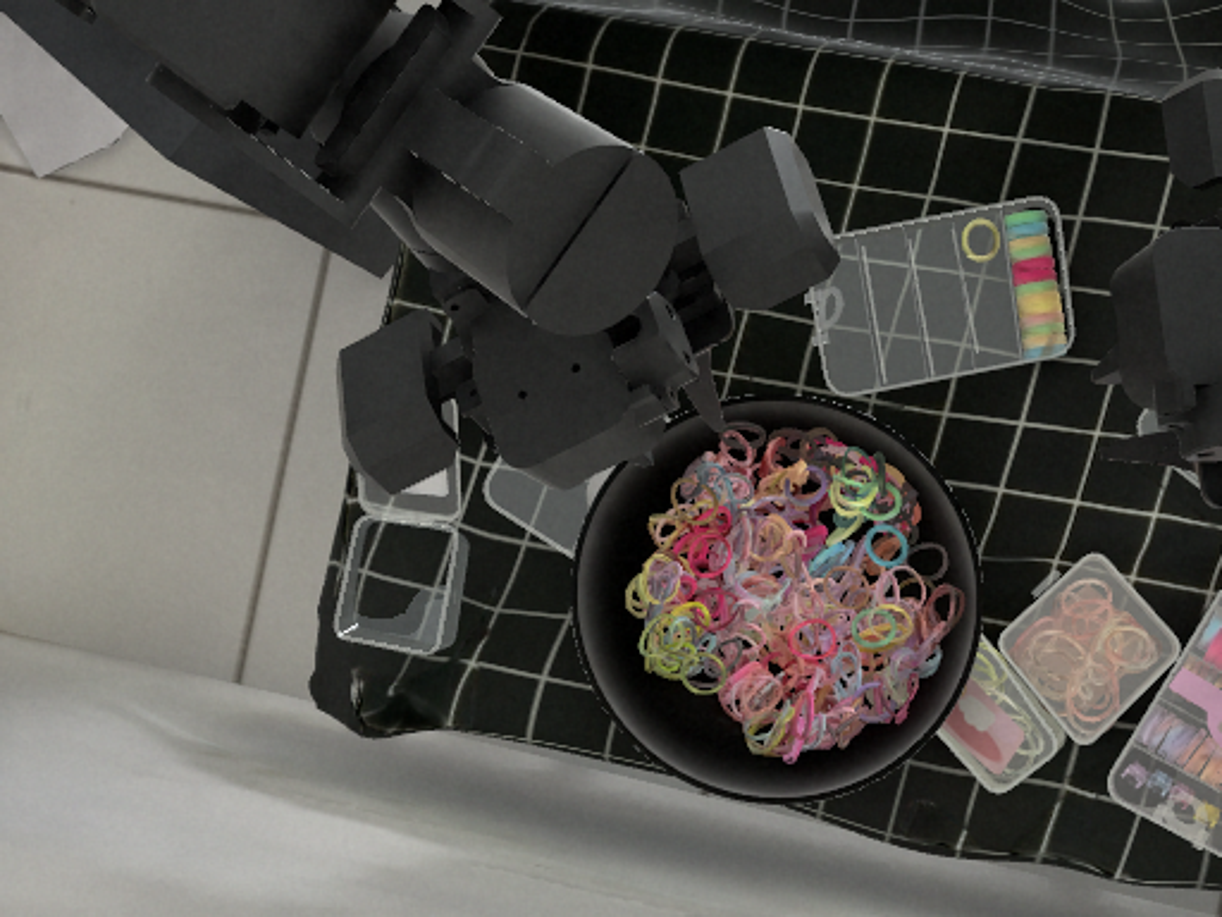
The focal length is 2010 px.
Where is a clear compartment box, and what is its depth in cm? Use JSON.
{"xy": [915, 282], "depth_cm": 96.1}
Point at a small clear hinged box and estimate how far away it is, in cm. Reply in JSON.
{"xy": [406, 634], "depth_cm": 97.8}
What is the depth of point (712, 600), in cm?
94.8
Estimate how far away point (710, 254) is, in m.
0.668
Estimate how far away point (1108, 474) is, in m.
0.932
